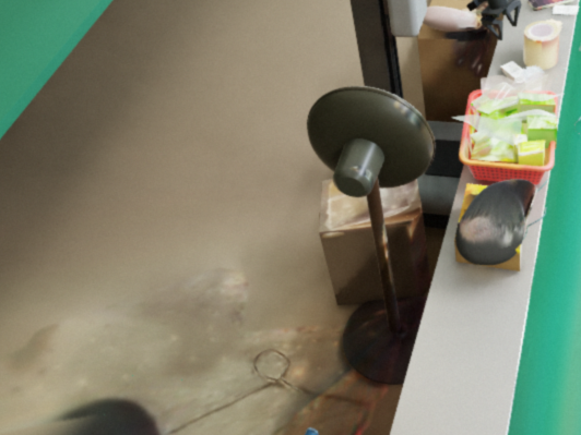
- real distance point column 129, row 345 to the standing fan at column 388, row 152: 1.35 m.
- front-most of the standing fan at column 388, row 152, point column 410, row 292: The standing fan at column 388, row 152.
- farther from camera (point column 343, row 116 vs point column 129, row 345): Point column 129, row 345.
- point column 312, row 184 camera depth: 3.55 m.
- point column 403, row 242 → point column 343, row 116 length: 0.65 m.
- 3D dist point column 410, row 292 to point column 312, row 184: 0.76 m.
- point column 223, row 105 vs point column 550, row 7 nearer: Point column 550, row 7.
